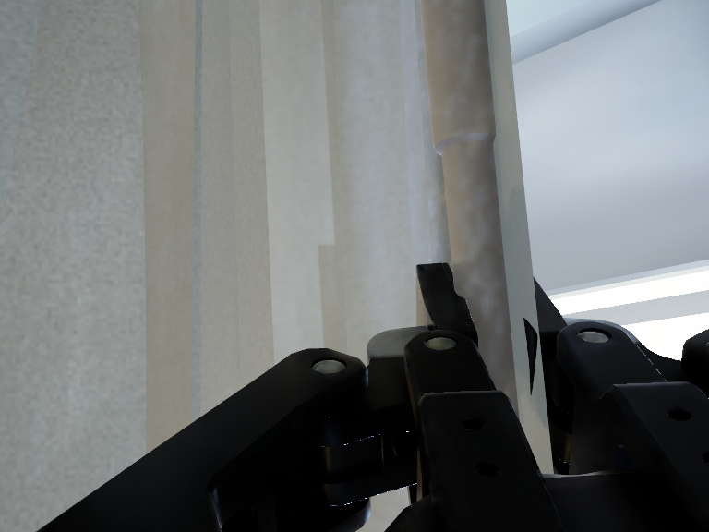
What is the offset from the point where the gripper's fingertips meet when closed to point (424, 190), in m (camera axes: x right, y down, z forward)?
(-0.007, -0.028, 0.034)

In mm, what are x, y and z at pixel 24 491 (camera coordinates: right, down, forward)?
(-83, 57, 195)

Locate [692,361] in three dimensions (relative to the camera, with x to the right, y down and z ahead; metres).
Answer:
(0.052, 0.015, 0.118)

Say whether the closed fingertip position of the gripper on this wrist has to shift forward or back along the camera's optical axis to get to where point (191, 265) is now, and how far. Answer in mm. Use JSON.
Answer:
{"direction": "forward", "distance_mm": 44}

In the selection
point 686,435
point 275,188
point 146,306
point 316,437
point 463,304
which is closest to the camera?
point 686,435

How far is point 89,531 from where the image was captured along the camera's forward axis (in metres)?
0.085

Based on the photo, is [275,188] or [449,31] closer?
[449,31]

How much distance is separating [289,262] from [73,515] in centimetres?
10.6

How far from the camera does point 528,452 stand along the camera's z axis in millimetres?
89

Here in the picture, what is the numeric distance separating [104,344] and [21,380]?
0.022 m

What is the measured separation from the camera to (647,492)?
0.092 m

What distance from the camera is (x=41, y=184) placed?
0.215 meters

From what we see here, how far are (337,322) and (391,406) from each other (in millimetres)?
68

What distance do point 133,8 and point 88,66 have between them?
0.024 metres

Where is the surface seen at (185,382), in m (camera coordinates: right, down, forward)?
(-0.045, 0.031, 0.207)

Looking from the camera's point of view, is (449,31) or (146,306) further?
(146,306)

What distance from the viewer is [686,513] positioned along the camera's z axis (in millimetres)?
81

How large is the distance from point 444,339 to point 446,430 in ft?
0.106

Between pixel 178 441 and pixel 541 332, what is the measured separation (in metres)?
0.064

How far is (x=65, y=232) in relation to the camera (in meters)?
0.213

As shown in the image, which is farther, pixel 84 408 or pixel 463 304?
pixel 84 408

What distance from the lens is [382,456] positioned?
120 mm

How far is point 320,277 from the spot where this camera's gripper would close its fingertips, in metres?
0.037

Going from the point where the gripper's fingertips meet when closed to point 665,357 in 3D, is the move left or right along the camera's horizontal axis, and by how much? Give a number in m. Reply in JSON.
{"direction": "right", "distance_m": 0.026}

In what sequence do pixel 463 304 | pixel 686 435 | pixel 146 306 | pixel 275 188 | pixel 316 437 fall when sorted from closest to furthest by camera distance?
pixel 686 435, pixel 316 437, pixel 463 304, pixel 275 188, pixel 146 306

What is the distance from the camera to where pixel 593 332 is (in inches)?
4.93

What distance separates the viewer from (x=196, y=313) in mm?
219
